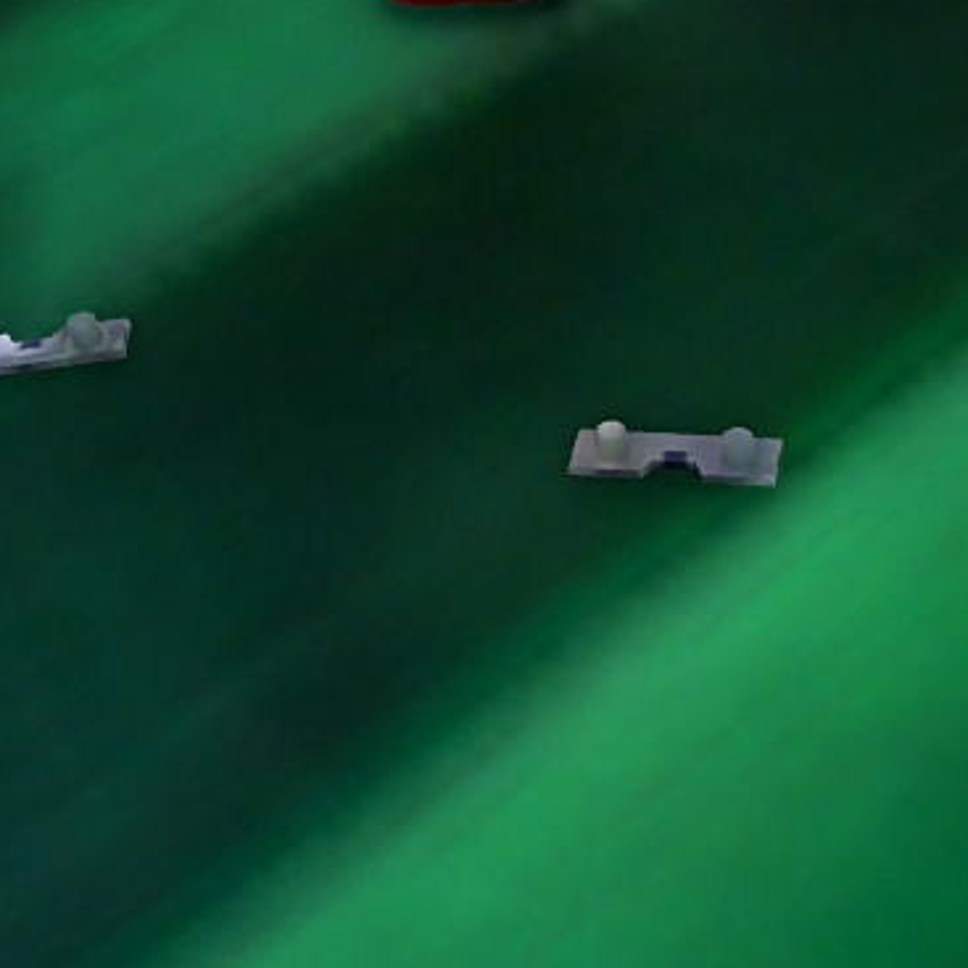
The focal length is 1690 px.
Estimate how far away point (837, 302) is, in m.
0.359
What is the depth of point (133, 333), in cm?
37.1
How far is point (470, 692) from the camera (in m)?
0.305
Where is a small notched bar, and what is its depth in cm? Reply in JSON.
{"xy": [737, 460], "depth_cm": 32.6}
